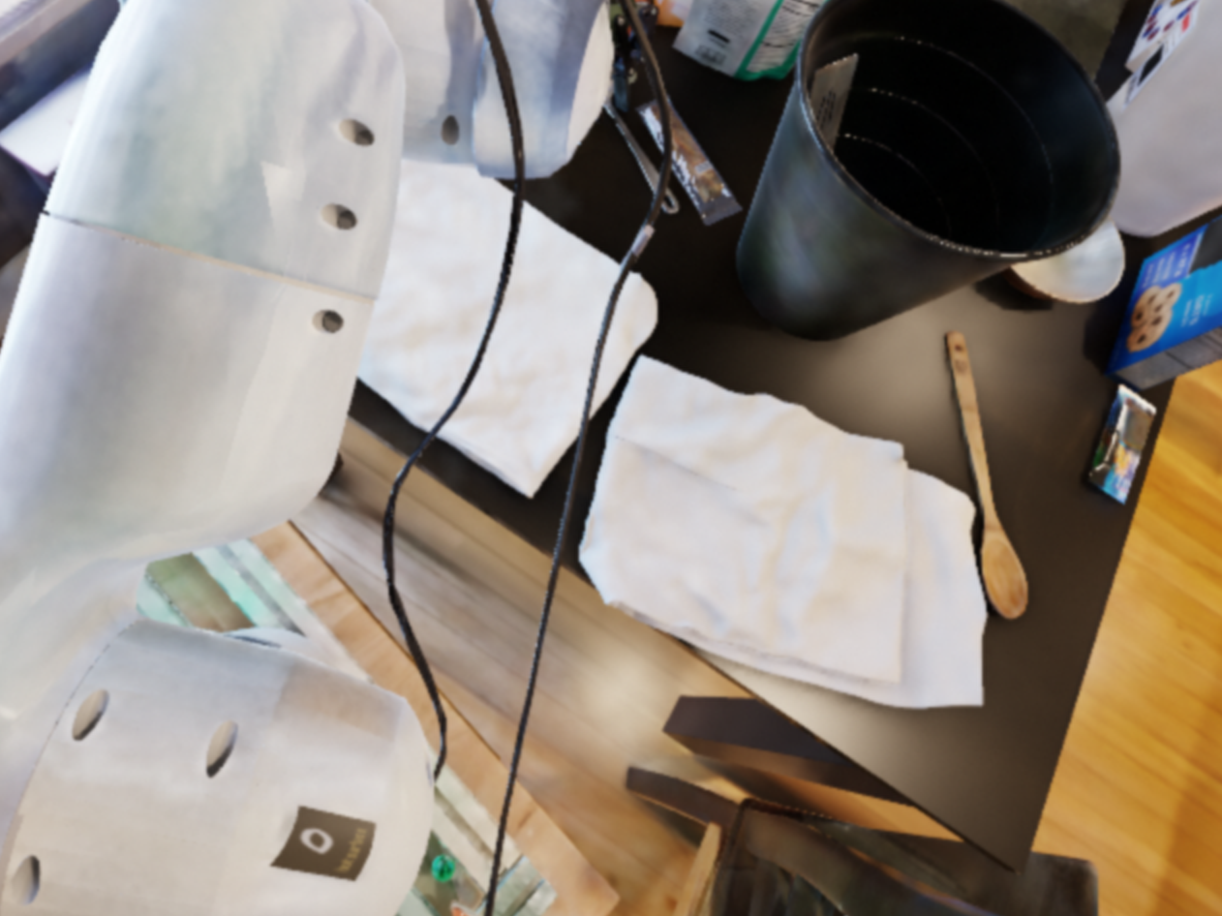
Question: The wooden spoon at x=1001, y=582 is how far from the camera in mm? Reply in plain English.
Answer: About 781 millimeters from the camera.

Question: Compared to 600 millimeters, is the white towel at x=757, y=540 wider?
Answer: no

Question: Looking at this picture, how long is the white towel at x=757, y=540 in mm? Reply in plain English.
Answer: Looks like 379 millimeters.

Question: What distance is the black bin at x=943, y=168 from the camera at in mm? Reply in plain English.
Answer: The black bin at x=943, y=168 sits about 786 millimeters away.

